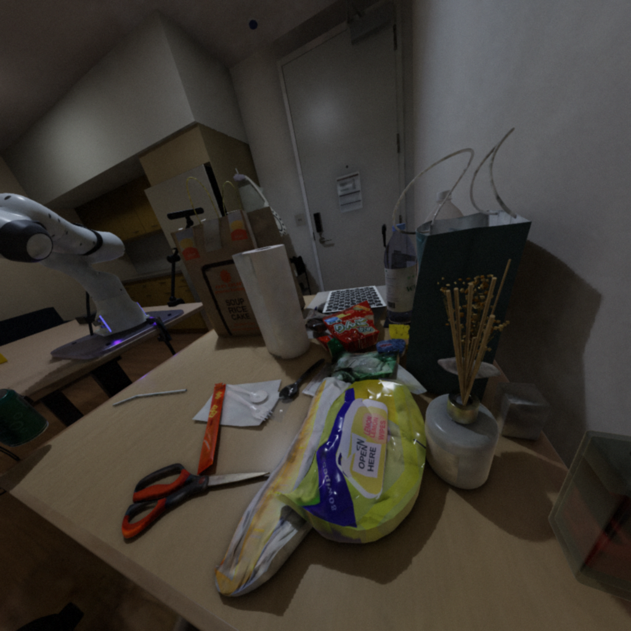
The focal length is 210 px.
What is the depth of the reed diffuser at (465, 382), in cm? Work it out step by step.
Physical span ≈ 23.5 cm
Edges: (456, 486), (476, 276)
Span in pixels = √((476 - 456)² + (486 - 276)²) = 211 px
Distance from the camera = focal length · physical span / span in pixels = 210 · 23.5 / 211 = 23.4 cm
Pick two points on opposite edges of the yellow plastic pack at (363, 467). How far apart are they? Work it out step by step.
Physical span ≈ 22.4 cm
Edges: (317, 531), (423, 386)
Span in pixels = √((423 - 317)² + (531 - 386)²) = 180 px
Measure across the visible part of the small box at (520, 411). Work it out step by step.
Physical span ≈ 7.2 cm
Edges: (517, 437), (524, 383)
Span in pixels = √((524 - 517)² + (437 - 383)²) = 54 px
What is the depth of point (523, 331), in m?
0.334
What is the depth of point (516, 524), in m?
0.206
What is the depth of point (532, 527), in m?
0.202
